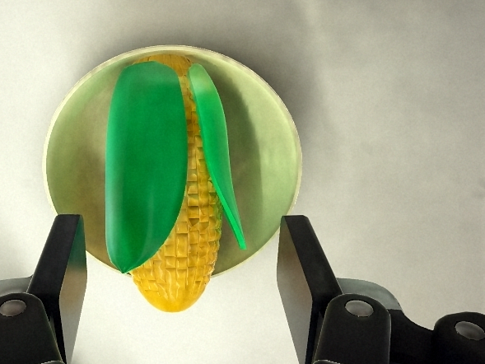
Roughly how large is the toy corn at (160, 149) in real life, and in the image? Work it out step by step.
Physical size ≈ 8.0 cm
Endpoints: (145, 56), (186, 309)
Apparent size = √((186 − 145)² + (309 − 56)²) = 256 px
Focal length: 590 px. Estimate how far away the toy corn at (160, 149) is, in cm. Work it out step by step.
Depth = focal length × physical size / apparent size = 590 × 8.0 / 256 = 18.4 cm
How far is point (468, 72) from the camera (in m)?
0.208
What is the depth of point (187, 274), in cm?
18.3
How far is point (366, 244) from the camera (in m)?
0.240
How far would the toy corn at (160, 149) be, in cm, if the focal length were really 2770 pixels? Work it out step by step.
Depth = focal length × physical size / apparent size = 2770 × 8.0 / 256 = 86.6 cm
